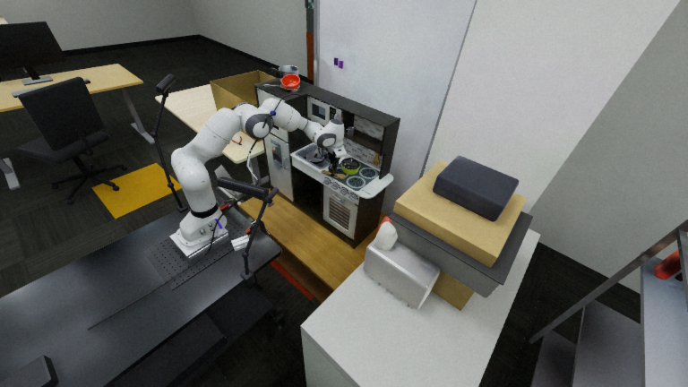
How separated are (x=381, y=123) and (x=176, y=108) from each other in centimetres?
211.7

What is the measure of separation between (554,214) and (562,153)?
5.412 feet

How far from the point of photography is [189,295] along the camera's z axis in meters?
1.170

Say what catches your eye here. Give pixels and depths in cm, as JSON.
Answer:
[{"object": "dark box", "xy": [489, 196], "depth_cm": 75.1}, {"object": "brown box", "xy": [455, 295], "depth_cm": 84.3}, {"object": "flat carton", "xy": [475, 227], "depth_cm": 75.5}, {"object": "grey storage bin", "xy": [421, 238], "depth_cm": 79.4}, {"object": "oven door", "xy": [337, 215], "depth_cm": 186.8}, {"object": "grey container", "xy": [414, 280], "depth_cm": 78.8}]

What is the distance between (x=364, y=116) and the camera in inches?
59.28

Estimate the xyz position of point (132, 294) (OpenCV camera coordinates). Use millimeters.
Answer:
(-897, 427, 1160)

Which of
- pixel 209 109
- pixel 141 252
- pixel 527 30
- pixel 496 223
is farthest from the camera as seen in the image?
pixel 209 109

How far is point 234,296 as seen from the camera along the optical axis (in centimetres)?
179.5

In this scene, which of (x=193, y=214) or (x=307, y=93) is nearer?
(x=193, y=214)

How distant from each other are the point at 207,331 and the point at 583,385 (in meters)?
1.835

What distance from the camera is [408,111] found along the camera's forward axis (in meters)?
1.702

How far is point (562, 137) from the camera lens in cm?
101.2

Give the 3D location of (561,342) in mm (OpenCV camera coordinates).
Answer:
(1347, 925, 1698)

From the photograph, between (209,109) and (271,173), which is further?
(209,109)

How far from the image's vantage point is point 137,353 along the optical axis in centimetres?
99.5

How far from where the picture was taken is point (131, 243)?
135.6cm

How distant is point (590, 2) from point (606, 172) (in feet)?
5.542

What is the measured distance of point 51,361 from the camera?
95.3 cm
